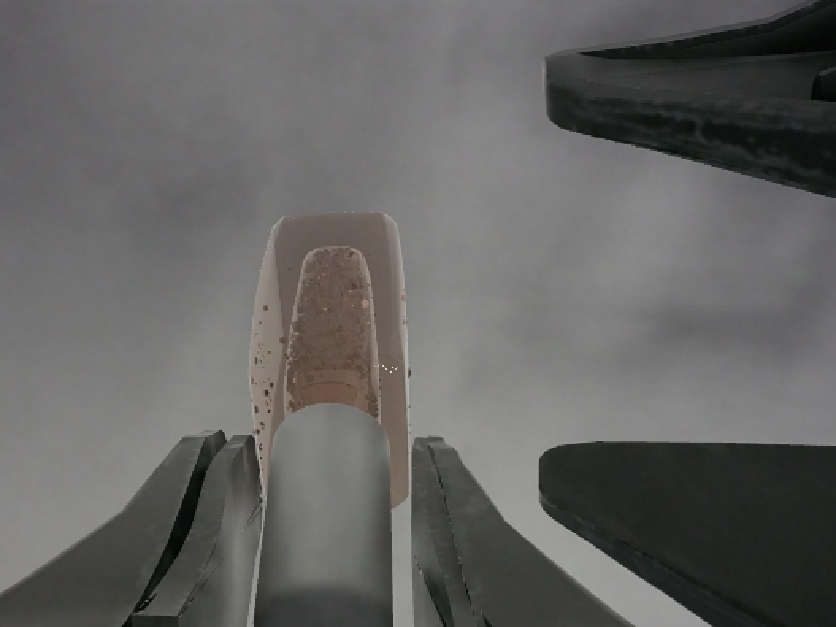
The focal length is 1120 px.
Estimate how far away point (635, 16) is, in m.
0.18
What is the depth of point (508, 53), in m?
0.19
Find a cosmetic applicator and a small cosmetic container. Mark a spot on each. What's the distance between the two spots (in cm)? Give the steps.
Cosmetic applicator: pixel (340, 567), depth ≈ 11.4 cm
Small cosmetic container: pixel (321, 345), depth ≈ 13.7 cm
Difference across the image ≈ 2.2 cm
Depth difference = 13.7 − 11.4 = 2.3 cm
Straight-line distance = √(difference across the image² + depth difference²) = √(2.2² + 2.3²) = 3.2 cm
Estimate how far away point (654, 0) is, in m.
0.18
